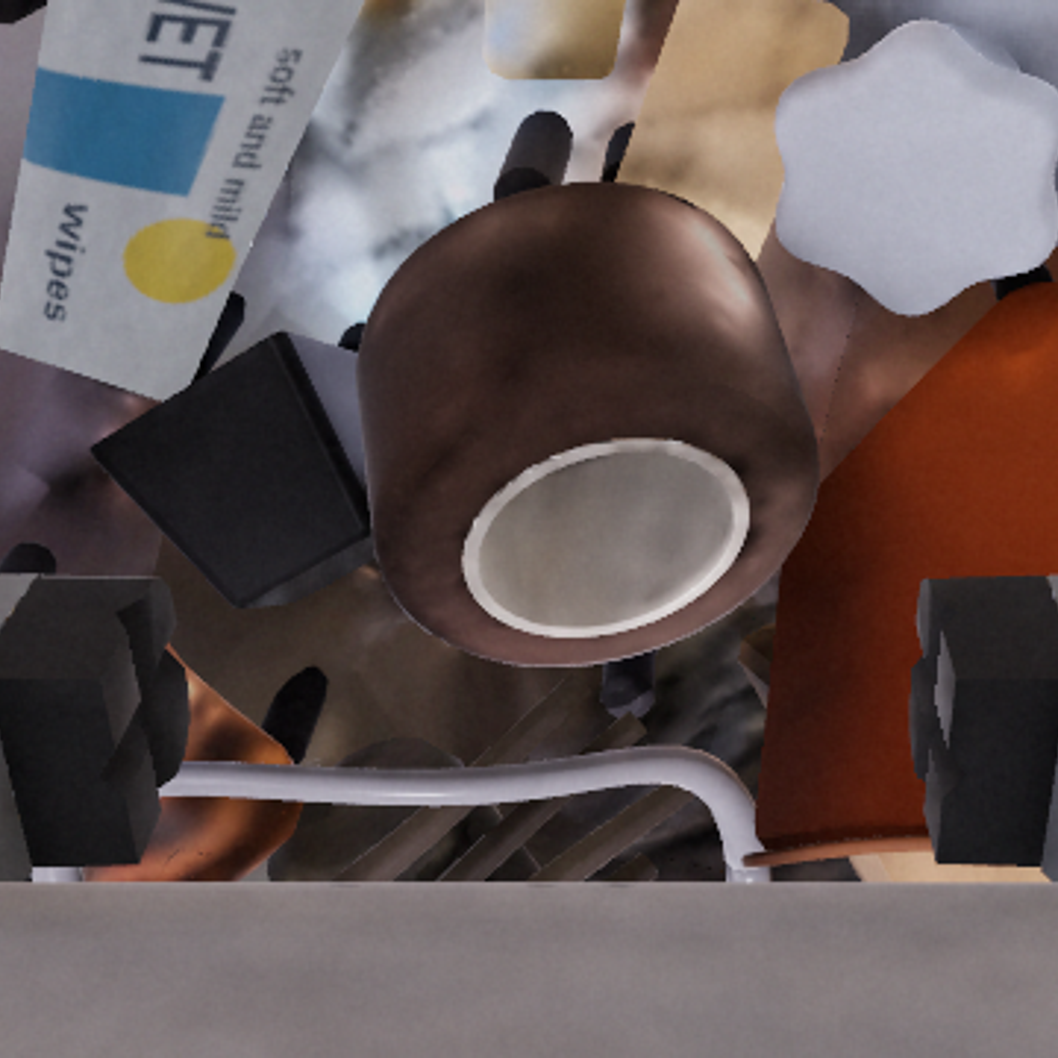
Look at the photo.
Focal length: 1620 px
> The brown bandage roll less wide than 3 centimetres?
no
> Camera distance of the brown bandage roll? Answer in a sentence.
I'd say 15.2 centimetres.
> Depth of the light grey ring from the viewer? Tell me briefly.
Estimated at 19.5 centimetres.
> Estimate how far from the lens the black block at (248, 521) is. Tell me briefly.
About 18.7 centimetres from the camera.
